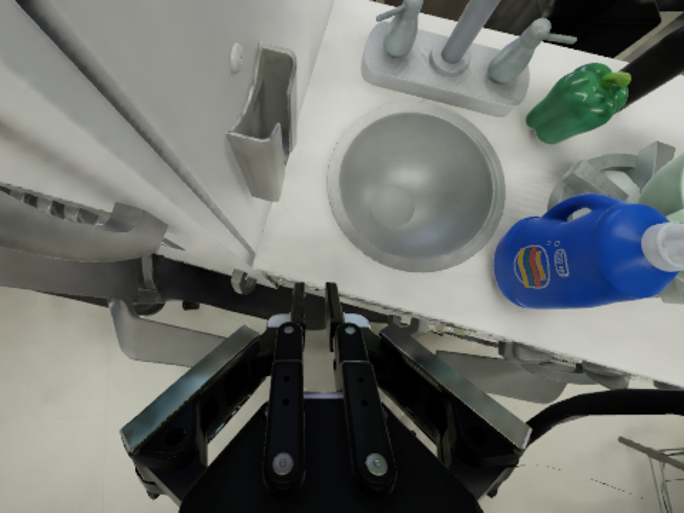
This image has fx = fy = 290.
How far apart, point to point, are the green pepper @ x=576, y=111 and the blue bottle @ x=562, y=262?
(a) 6 cm (b) 29 cm (c) 14 cm (d) 60 cm
c
Estimate the real-world distance between the surface at x=77, y=297 and the surface at x=566, y=476.
(a) 601 cm (b) 176 cm (c) 326 cm (d) 1110 cm
b
Work out whether the dark bottle @ x=657, y=64 or the surface at x=267, y=143 is the more distant one.
(a) the surface at x=267, y=143 (b) the dark bottle @ x=657, y=64
b
How far away from the viewer does the tap knob @ x=510, y=67 sit?
(a) 7 cm (b) 27 cm (c) 13 cm (d) 3 cm
b
If I'm looking through this camera, how far away is the tap spout @ x=451, y=50?
(a) 128 cm (b) 45 cm (c) 76 cm (d) 27 cm
d
what is distance of the green pepper @ x=576, y=111 to the camera
(a) 26 cm (b) 14 cm (c) 46 cm (d) 84 cm
a
What's the range from the camera to the blue bottle @ x=562, y=262?
(a) 21 cm (b) 29 cm
a
